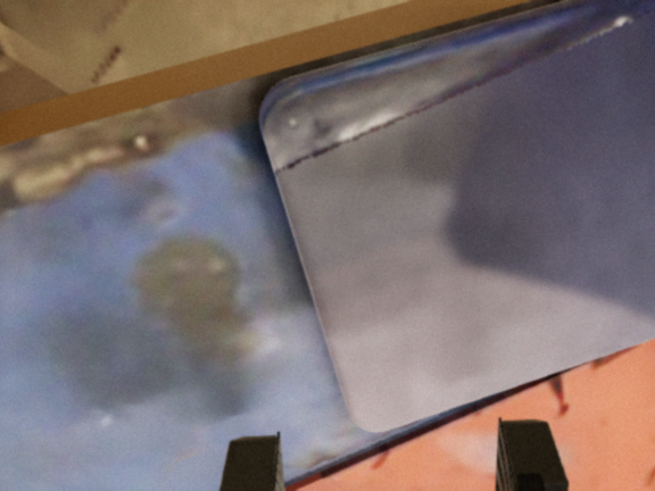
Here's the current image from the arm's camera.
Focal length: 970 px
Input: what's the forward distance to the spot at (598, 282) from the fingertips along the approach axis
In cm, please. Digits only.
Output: 2.7
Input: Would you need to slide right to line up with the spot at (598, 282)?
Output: Yes
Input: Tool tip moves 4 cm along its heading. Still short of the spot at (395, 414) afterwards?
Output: No
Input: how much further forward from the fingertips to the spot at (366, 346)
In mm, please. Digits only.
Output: 15
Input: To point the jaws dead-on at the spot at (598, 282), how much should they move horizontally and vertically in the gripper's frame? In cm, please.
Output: right 4.3, up 1.9
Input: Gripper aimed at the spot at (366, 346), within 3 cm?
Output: Yes
